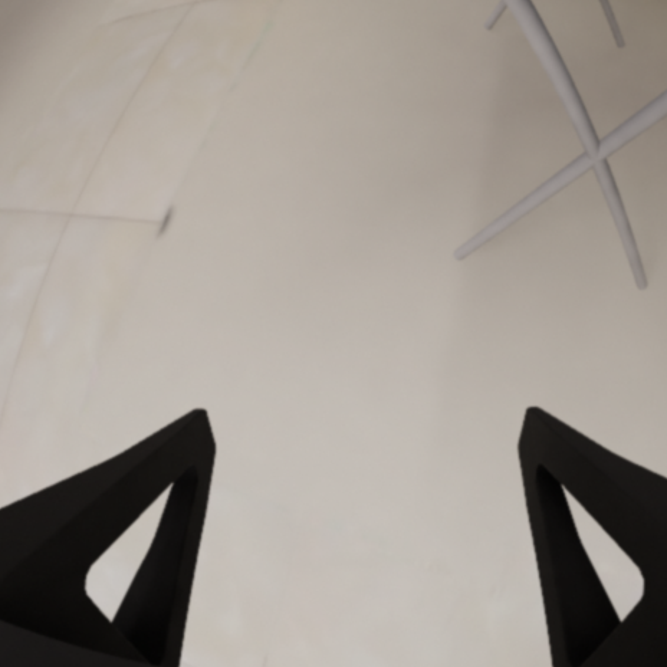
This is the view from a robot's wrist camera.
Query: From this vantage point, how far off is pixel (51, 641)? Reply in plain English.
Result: The depth is 3.7 centimetres.
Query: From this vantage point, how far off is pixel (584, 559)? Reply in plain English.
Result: The depth is 8.6 centimetres.
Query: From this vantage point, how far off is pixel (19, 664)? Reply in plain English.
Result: The depth is 3.4 centimetres.
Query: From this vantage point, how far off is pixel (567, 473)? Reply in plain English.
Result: The depth is 8.3 centimetres.
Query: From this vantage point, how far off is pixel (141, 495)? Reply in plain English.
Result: The depth is 8.0 centimetres.
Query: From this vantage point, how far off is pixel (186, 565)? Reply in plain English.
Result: The depth is 9.6 centimetres.
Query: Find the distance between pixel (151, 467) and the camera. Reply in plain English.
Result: 8.4 centimetres or so.
